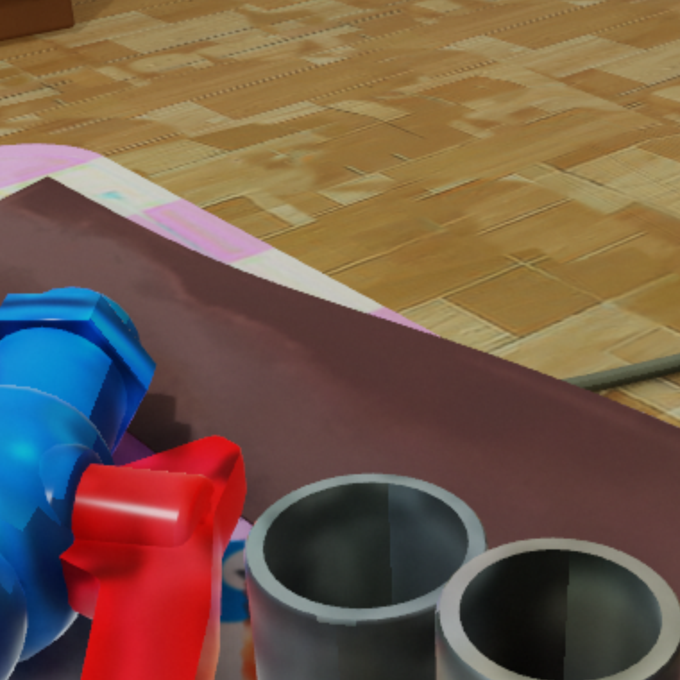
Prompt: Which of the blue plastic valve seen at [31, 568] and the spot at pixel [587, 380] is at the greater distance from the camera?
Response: spot at pixel [587, 380]

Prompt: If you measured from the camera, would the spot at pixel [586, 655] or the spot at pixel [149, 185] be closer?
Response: spot at pixel [586, 655]

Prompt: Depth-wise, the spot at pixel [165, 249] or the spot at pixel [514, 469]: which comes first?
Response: spot at pixel [514, 469]

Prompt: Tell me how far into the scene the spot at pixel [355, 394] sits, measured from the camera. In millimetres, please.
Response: 240

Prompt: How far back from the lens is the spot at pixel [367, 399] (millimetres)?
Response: 238

